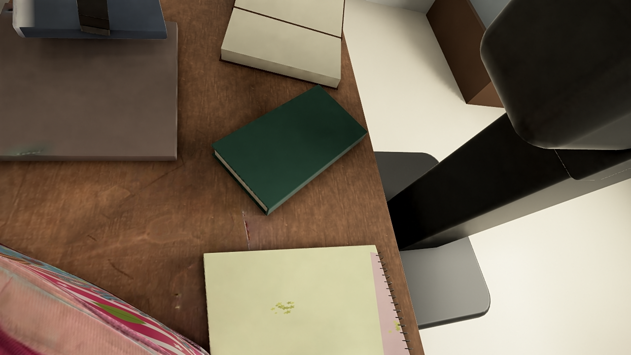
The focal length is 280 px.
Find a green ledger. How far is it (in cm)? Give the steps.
Location: (285, 147)
Opposite edges: (266, 113), (316, 176)
Size in the image = √((316 - 266)² + (176 - 113)²) = 80 px
Physical size ≈ 11.0 cm
Distance from the camera = focal length × physical size / size in the image = 280 × 11.0 / 80 = 38.5 cm
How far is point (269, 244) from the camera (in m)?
0.326
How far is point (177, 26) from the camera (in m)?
0.440
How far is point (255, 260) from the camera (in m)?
0.297
